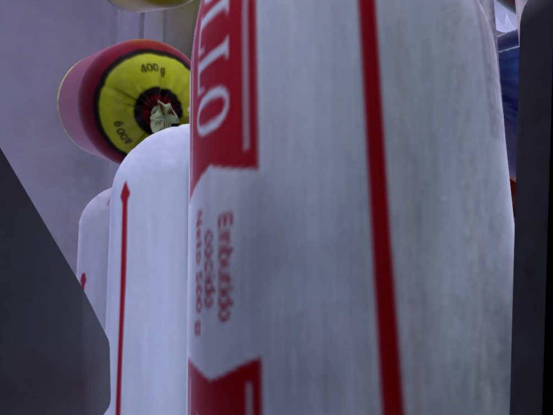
i need the depth for the spot at <23, 232>
=> 7.3 centimetres
i need the depth for the spot at <477, 310>
=> 9.0 centimetres
i need the depth for the spot at <30, 144>
=> 50.9 centimetres
i need the depth for the spot at <335, 244>
=> 9.0 centimetres
i need the depth for the spot at <372, 7>
=> 9.7 centimetres
